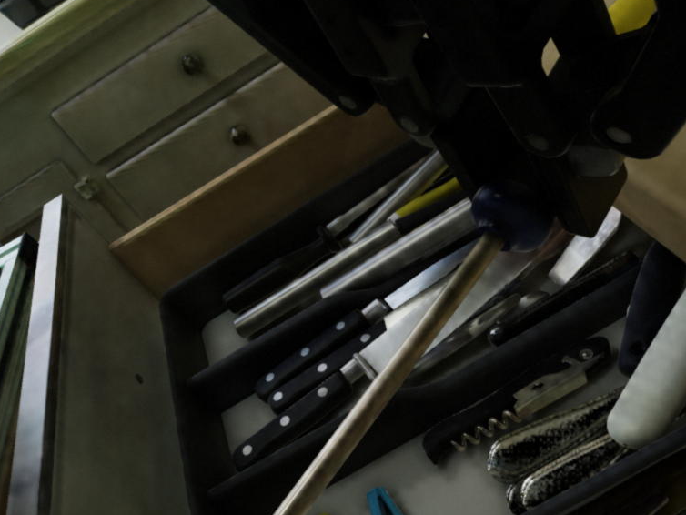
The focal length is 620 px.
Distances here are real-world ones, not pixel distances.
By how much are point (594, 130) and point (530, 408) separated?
28.4cm

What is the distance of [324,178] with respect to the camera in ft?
1.905

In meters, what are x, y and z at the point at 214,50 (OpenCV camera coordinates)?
(-0.203, -0.322, 0.984)

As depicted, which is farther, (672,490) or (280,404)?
(280,404)

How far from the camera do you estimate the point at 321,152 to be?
22.23 inches

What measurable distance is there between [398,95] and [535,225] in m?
0.048

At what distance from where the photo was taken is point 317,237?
1.856 feet

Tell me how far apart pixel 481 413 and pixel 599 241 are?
0.133 metres

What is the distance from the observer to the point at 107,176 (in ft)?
3.399

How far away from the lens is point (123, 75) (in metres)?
0.958

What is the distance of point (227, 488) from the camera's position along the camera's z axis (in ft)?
1.273

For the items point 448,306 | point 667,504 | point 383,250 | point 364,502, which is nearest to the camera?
point 448,306

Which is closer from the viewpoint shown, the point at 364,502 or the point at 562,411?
the point at 562,411

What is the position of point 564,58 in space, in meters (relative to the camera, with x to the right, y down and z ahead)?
(0.047, -0.042, 0.138)

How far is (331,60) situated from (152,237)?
1.390 feet

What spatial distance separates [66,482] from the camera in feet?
1.026

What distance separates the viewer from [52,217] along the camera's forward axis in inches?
19.80
